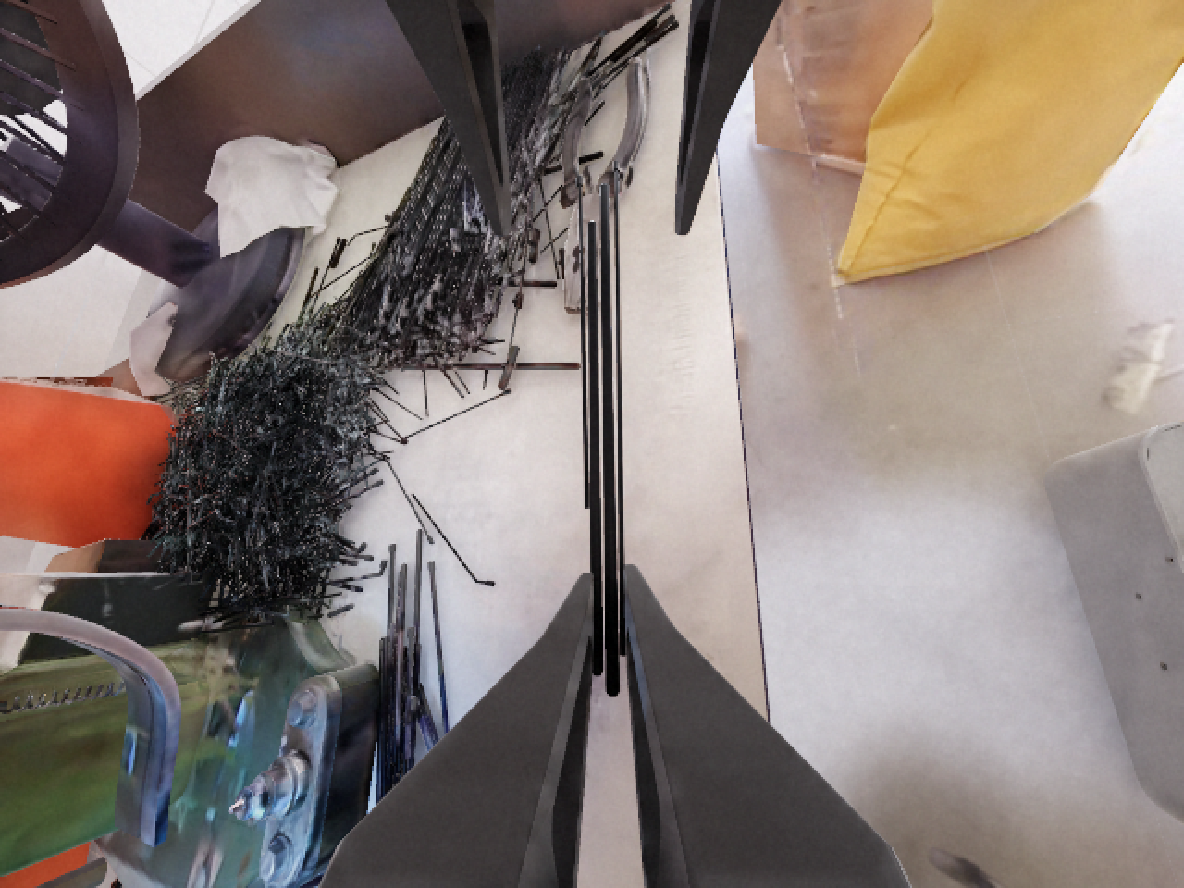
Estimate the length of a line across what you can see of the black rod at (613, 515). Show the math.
True span ~ 16.4 cm
Edges: (610, 209), (616, 695)
Apparent span = sqrt((616 - 610)**2 + (695 - 209)**2) = 486 px
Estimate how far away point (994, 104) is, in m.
0.609
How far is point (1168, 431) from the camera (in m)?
0.491
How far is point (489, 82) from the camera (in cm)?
13.4
